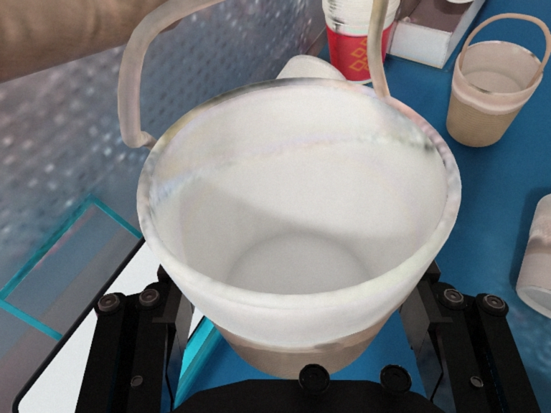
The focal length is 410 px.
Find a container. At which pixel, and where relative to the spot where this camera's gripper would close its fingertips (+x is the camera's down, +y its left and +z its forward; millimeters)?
(272,205), offset (-15, 7, 8)

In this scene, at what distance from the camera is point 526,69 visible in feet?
1.125

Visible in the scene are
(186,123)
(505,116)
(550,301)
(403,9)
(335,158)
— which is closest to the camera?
(186,123)

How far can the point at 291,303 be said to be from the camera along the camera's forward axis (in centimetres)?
6.8

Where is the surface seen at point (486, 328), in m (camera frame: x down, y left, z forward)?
(0.029, -0.050, 0.097)

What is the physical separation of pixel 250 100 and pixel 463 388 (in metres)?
0.085

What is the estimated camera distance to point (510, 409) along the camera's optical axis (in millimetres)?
81

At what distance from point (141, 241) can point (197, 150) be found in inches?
7.35

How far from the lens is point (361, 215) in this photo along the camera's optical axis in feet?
0.432

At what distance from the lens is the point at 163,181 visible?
0.318ft

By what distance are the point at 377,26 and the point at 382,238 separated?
0.203ft

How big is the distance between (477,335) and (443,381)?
0.021 metres

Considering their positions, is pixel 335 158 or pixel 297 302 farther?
pixel 335 158

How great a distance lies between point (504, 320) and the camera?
0.099 m

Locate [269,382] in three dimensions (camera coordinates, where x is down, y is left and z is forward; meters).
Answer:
(0.035, 0.001, 0.082)

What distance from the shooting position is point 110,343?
0.094m

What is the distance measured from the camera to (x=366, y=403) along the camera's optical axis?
0.079 m

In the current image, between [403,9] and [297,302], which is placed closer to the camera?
[297,302]
